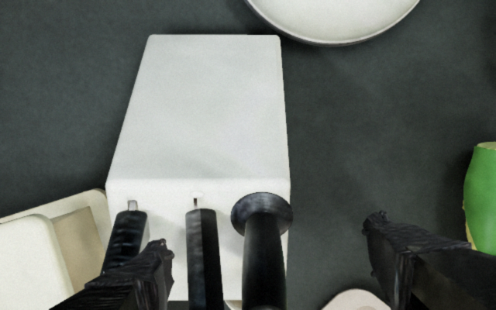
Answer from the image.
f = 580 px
What is the depth gap between the gripper fingertips and the toy sharpening steel at pixel (248, 216), along the approach direction only? Answer in a sentence.
The fingertips would draw level with the toy sharpening steel at pixel (248, 216) after a forward move of 63 mm.
Determine whether the toy kitchen knife at pixel (199, 280) is positioned to the right of the gripper in the frame. True or false?
False
How far ahead of the fingertips is the toy kitchen knife at pixel (199, 280), measured along the gripper's pointing direction? Answer in a sentence.
Along the tool axis, the toy kitchen knife at pixel (199, 280) sits beyond the tool tip by 33 mm.
Tell me how to nudge the arm so it's aiming right at pixel (43, 251). Answer in a sentence.
In the plane perpendicular to the gripper's axis, the tool must move to align with pixel (43, 251) by 87 mm left and 61 mm down.
What advance is still needed to bring the fingertips level with pixel (43, 251)? Answer in a sentence.
Counting only the direction the gripper points, pixel (43, 251) is ahead of the jaw tips by 80 mm.
In order to align with pixel (337, 49), should the arm translate left or right? Answer in a sentence.
Horizontally, pixel (337, 49) is offset from the gripper to the right.
how to center the jaws on pixel (26, 303)? left or right, up or down, how much
Answer in a sentence.
Along its own axes, the gripper should go toward pixel (26, 303) by 94 mm left and 80 mm down.
Would the gripper still be short of pixel (26, 303) after advancing 160 mm in the direction it points? True or false?
False
